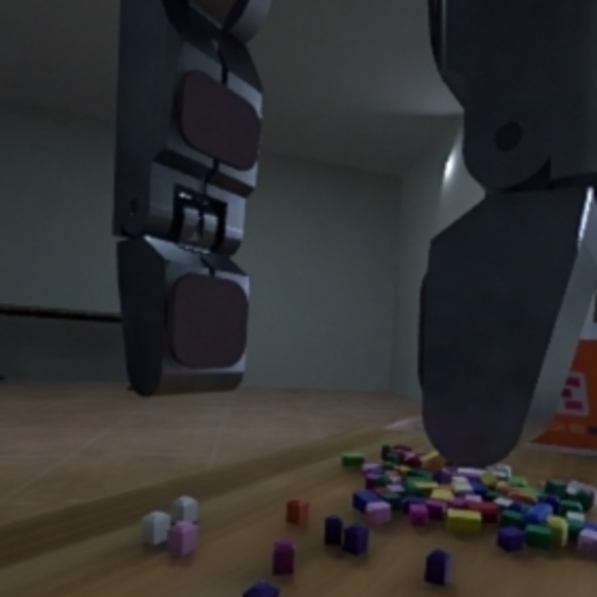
### please estimate depth for pixel (530, 479)
26.1 cm

### How long would a straight line from pixel (233, 342) to pixel (568, 524) be?
17.8 cm

### So is pixel (458, 560) further from the camera than 9 cm, would you say? True or false?
True

### What's the depth of pixel (551, 526) in this frame?
16.2 cm

